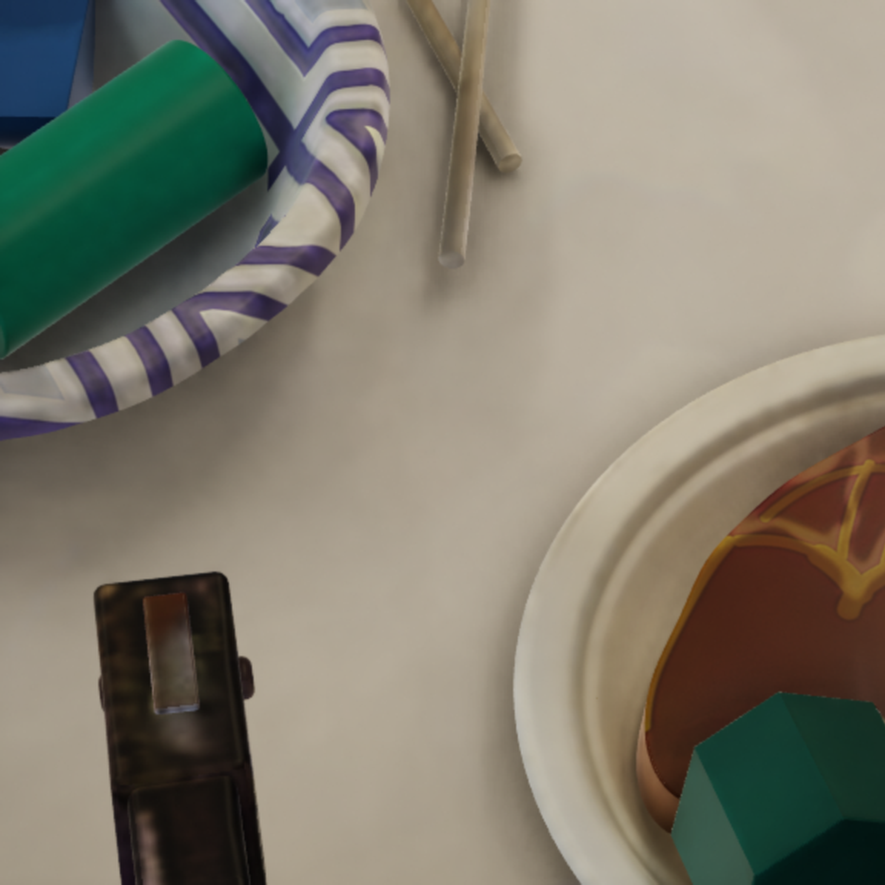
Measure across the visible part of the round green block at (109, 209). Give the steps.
Actual size ~ 2.9 cm
Opposite edges: (49, 122), (144, 259)
Apparent size = sqrt((144 - 49)**2 + (259 - 122)**2) = 167 px
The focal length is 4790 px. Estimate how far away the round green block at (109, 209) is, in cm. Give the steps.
Distance from the camera = focal length * actual size / apparent size = 4790 * 2.9 / 167 = 83.2 cm
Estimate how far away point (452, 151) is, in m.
0.856
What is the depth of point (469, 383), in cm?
83.2
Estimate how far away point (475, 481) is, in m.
0.818
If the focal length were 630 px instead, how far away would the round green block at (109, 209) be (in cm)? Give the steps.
Distance from the camera = focal length * actual size / apparent size = 630 * 2.9 / 167 = 10.9 cm
